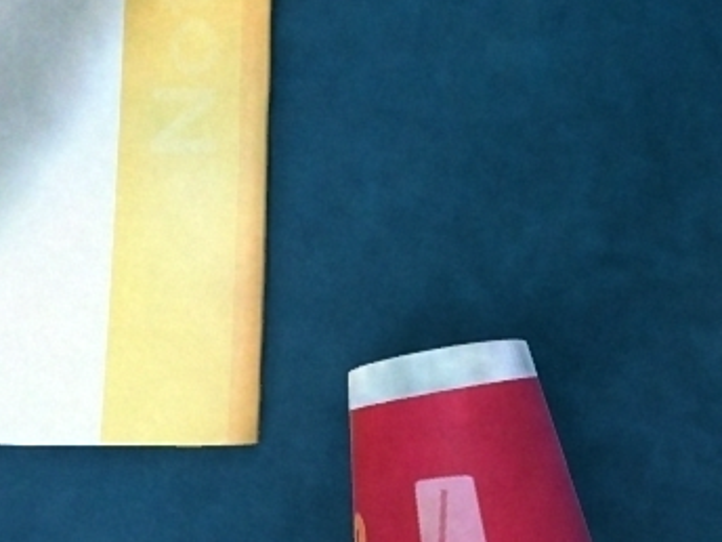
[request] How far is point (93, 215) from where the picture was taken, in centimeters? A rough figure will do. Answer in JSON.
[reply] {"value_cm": 21}
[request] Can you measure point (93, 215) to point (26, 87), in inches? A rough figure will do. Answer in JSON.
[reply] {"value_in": 2}
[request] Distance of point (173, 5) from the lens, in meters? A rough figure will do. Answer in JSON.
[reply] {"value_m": 0.22}
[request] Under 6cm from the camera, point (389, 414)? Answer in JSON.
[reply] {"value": false}
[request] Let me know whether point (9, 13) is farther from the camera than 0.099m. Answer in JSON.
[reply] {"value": true}
